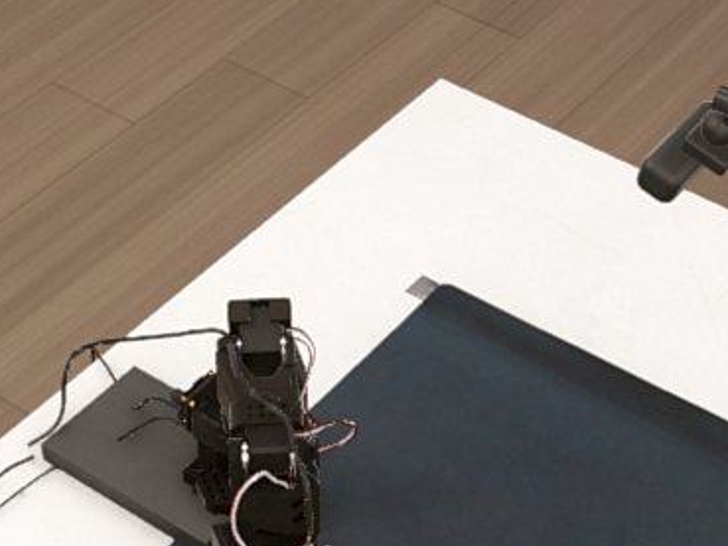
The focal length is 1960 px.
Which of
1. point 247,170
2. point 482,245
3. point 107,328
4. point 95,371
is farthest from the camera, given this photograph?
point 247,170

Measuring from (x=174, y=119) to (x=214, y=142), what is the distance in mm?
94

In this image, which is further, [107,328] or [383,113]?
[383,113]

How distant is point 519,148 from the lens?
2.097 meters

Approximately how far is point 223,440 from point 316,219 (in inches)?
15.50

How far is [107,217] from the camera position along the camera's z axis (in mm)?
3134

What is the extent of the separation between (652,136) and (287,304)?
74.23 inches

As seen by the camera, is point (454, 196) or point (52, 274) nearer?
point (454, 196)

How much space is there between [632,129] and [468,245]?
1401 mm

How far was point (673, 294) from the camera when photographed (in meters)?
1.929

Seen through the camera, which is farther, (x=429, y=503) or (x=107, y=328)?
(x=107, y=328)

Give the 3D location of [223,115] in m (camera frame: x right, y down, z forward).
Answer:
(-0.237, -0.267, 3.333)

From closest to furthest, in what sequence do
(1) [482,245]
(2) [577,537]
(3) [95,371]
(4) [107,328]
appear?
1. (2) [577,537]
2. (3) [95,371]
3. (1) [482,245]
4. (4) [107,328]

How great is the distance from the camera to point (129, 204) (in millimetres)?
3160

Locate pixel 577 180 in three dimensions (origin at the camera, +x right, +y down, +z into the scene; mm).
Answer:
(224, -98, 2059)

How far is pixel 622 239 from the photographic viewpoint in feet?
6.528

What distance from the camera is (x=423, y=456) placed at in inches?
69.47

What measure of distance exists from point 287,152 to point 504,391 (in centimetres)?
149.1

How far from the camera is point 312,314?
6.245 feet

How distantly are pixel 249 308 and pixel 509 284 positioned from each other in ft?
1.564

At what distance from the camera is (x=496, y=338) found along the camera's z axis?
6.163 ft

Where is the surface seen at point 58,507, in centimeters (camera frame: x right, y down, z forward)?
(-26.7, 20.5, 171.9)

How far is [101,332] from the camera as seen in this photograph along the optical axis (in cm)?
294.1
